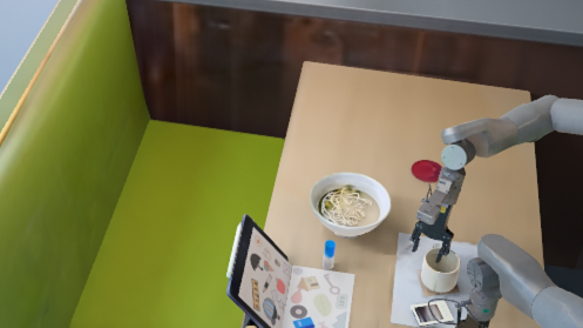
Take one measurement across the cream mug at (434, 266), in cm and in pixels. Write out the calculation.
Real span ~ 8.6 cm
Opposite edges: (422, 263), (458, 274)
Apparent span = sqrt((458 - 422)**2 + (274 - 263)**2) = 38 px
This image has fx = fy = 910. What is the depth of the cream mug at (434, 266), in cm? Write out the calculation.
Distance from the camera = focal length * real span / apparent span = 910 * 8.6 / 38 = 205.9 cm
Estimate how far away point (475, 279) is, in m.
1.770
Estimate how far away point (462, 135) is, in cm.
208.6
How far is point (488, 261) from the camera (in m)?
1.725
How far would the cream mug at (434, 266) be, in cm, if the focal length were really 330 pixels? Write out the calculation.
Distance from the camera = focal length * real span / apparent span = 330 * 8.6 / 38 = 74.7 cm
